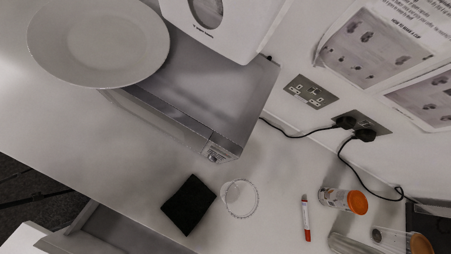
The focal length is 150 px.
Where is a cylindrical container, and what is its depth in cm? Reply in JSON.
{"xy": [332, 197], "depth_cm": 54.5}
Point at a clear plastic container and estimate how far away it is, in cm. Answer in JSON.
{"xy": [236, 201], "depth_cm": 52.0}
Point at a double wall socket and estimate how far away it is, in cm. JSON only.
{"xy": [320, 97], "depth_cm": 47.2}
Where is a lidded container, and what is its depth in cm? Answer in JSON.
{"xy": [394, 243], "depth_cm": 53.0}
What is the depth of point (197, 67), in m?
0.353
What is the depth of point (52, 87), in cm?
50.0
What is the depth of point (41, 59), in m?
0.259
